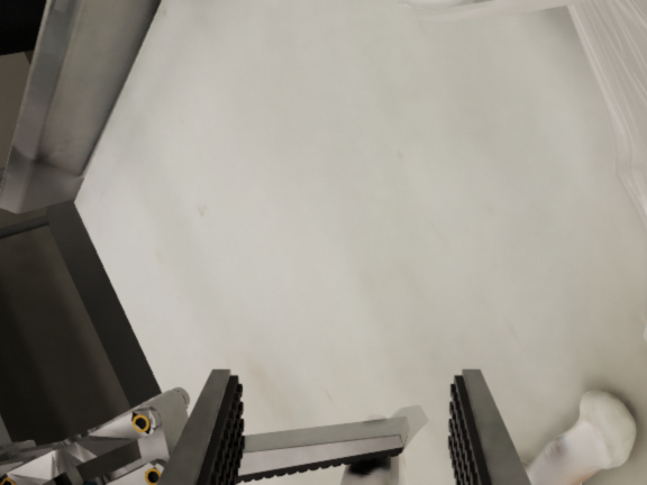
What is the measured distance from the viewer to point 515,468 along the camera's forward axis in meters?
0.152

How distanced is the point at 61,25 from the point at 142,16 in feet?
0.248

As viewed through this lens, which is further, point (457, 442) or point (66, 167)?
point (66, 167)

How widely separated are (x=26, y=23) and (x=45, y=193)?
23.0cm

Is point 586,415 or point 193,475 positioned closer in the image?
point 193,475

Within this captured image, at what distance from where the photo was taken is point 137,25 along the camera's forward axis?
2.555 ft

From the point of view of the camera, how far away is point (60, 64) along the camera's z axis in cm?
78.6

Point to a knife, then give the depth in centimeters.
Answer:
(592, 438), 44.5 centimeters

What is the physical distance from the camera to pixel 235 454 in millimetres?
180

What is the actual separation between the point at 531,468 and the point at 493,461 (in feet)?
1.229

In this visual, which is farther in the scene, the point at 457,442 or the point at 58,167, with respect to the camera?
the point at 58,167

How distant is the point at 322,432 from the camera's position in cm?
27.2

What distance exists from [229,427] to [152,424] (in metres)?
0.102

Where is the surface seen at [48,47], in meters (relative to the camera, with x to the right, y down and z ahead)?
(-0.260, -0.185, 0.766)

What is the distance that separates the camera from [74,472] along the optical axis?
0.300 meters

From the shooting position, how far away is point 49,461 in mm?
276

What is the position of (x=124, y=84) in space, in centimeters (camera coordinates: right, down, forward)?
(-21.8, -17.3, 88.1)

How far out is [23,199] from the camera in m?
1.053
